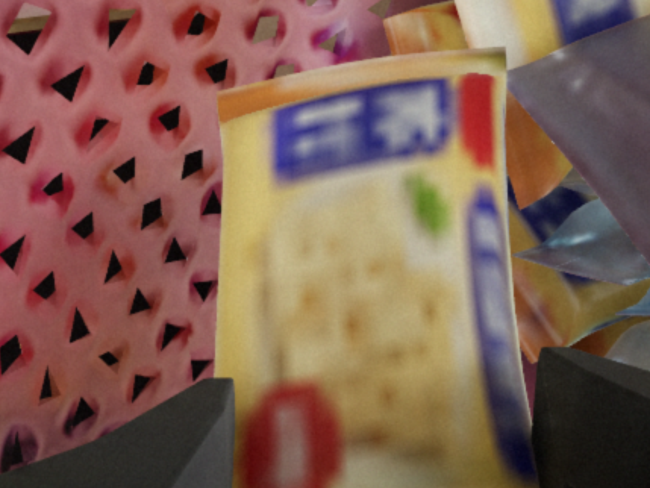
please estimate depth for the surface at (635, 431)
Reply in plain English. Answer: It's roughly 0.091 m from the lens.
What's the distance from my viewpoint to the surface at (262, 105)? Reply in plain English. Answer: 0.166 m or so.
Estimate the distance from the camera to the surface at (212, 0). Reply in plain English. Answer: Roughly 0.229 m.
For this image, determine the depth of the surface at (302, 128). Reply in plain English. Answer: Looks like 0.153 m.
